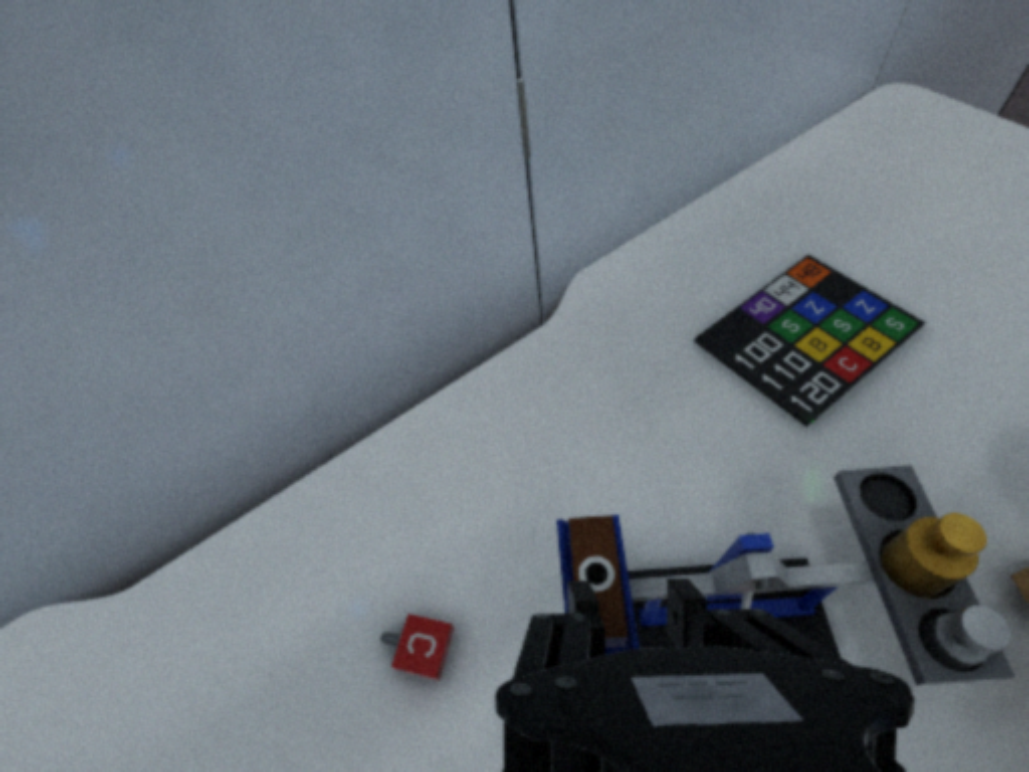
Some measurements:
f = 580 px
Give me the depth of the brass weight at <955, 535>.
A: 5.7 in B: 8.1 in C: 4.0 in
=> B
Work out whether the red block at <429, 646> or the chart at <843, 326> is the more distant one.
A: the red block B: the chart
=> B
If I drew a straight line from the small weight at <951, 640> to the brass weight at <955, 535>, how long would it be?
A: 1.6 in B: 0.7 in C: 0.5 in D: 1.1 in
=> A
Before I go further, how long is the brass weight at <955, 535>?
A: 2.5 in B: 1.6 in
=> B
